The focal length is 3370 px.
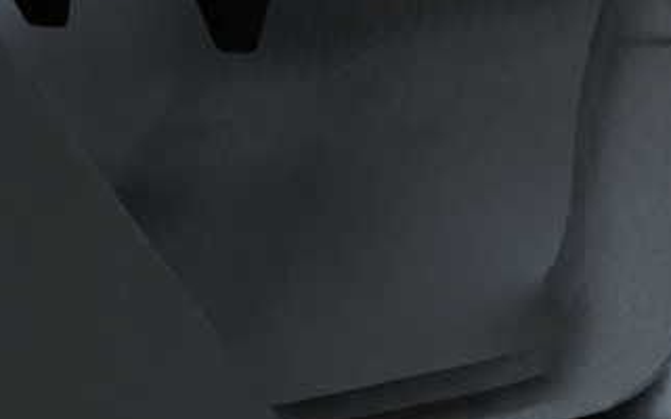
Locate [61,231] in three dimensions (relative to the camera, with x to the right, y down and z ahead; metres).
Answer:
(-0.048, 0.004, 0.585)

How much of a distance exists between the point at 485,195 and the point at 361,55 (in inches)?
2.42

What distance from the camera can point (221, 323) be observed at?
745 millimetres

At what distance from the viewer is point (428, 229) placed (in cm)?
73.0

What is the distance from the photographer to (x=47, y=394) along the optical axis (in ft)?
1.896

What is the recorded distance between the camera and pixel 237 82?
78.3 centimetres

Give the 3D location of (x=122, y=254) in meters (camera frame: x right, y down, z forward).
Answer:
(-0.038, 0.008, 0.606)

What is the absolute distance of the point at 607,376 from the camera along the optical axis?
71.0 cm

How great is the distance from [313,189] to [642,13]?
8.6 cm

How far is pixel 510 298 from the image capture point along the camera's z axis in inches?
27.84

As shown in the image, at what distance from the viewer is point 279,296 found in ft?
2.433

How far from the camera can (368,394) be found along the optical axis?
2.403 ft

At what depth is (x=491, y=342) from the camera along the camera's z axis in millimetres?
707

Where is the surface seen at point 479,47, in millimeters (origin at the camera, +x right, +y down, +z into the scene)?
(32, -36, 757)

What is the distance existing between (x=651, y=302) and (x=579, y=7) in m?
0.073
